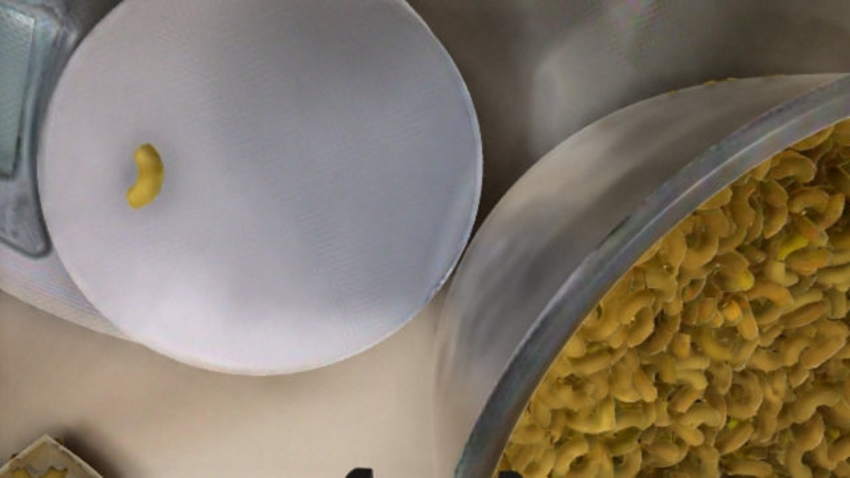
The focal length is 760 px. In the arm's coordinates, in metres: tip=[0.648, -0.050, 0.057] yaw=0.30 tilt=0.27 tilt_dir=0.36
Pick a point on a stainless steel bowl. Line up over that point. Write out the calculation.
Stainless steel bowl: pixel (481, 368)
Where the gripper would land: (336, 250)
Gap right in the picture ≈ 0.021 m
Gap up in the picture ≈ -0.006 m
Picture right, in the arm's axes = (cos(yaw), sin(yaw)) = (cos(0.30), sin(0.30)) = (0.955, 0.296)
Picture up, in the arm's axes = (-sin(yaw), cos(yaw)) = (-0.296, 0.955)
Move = gap right × picture right + gap up × picture up = 0.021 × (0.955, 0.296) + (-0.006) × (-0.296, 0.955) = (0.022, 0.000) m
New position = tip + move = (0.648, -0.050) + (0.022, 0.000) = (0.670, -0.050) m
Distance to move = √(0.022² + 0.000²) = 0.022 m
Lined up before moving (within 0.02 m)? 0.022 ≥ 0.02, so no
